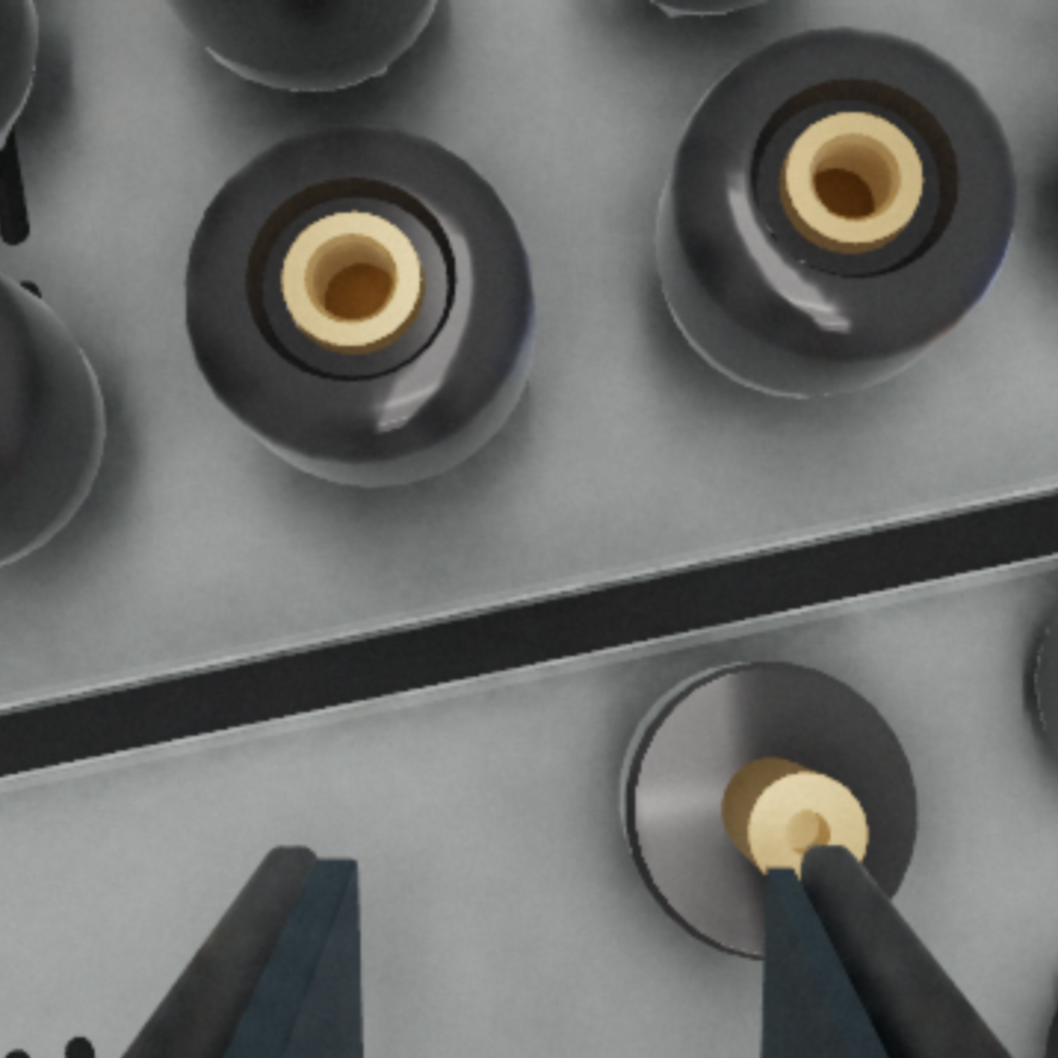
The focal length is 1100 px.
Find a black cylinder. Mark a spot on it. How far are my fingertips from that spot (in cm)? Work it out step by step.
Where the fingertips would meet: pixel (559, 987), depth ≈ 8.4 cm
Black cylinder: pixel (843, 161), depth ≈ 10.1 cm
Forward = object depth - fingertip depth = 10.1 - 8.4 = 1.7 cm
Right of the fingertips ≈ 2.6 cm
Down from the fingertips ≈ -6.9 cm
Straight-line distance = √(forward² + right² + down²) = √(1.7² + 2.6² + (-6.9)²) = 7.6 cm
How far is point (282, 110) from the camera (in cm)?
13.0
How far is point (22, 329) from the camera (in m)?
0.10
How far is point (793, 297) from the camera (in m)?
0.10
